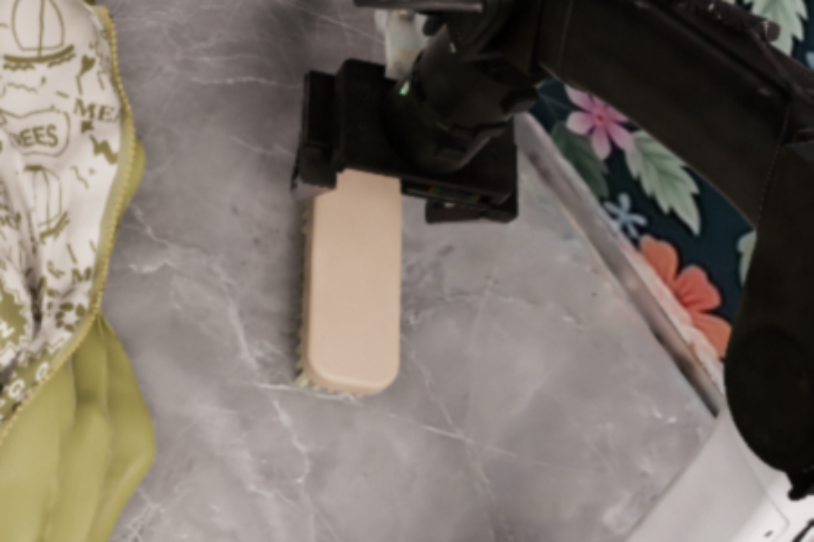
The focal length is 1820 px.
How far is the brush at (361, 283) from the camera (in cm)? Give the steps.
Real size ≈ 5.7 cm
Edge pixels: (304, 282), (399, 284)
Size in the image = √((399 − 304)² + (284 − 282)²) = 95 px
Depth = focal length × real size ÷ size in the image = 1820 × 5.7 ÷ 95 = 109.2 cm
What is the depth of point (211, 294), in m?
1.052
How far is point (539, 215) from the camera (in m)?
1.163
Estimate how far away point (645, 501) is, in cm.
110.9
